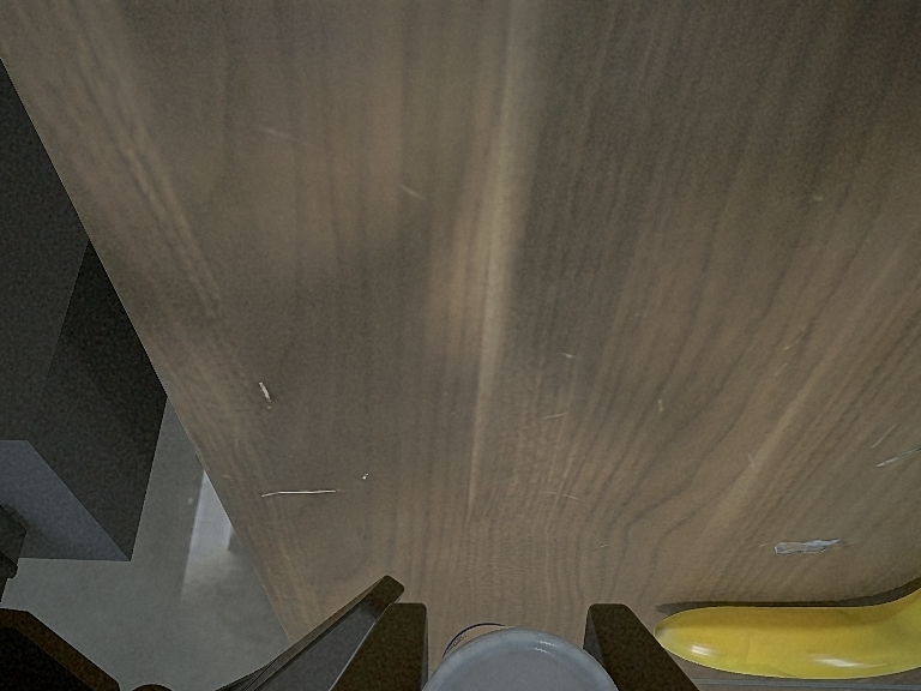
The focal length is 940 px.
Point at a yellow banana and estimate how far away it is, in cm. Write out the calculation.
Location: (897, 625)
Edge pixels: (786, 607), (793, 677)
Apparent size = √((793 − 786)² + (677 − 607)²) = 70 px
True size ≈ 3.6 cm
Depth = focal length × true size ÷ apparent size = 940 × 3.6 ÷ 70 = 48.3 cm
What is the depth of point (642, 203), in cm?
23.3
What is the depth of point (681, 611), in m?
0.522
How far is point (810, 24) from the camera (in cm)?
18.7
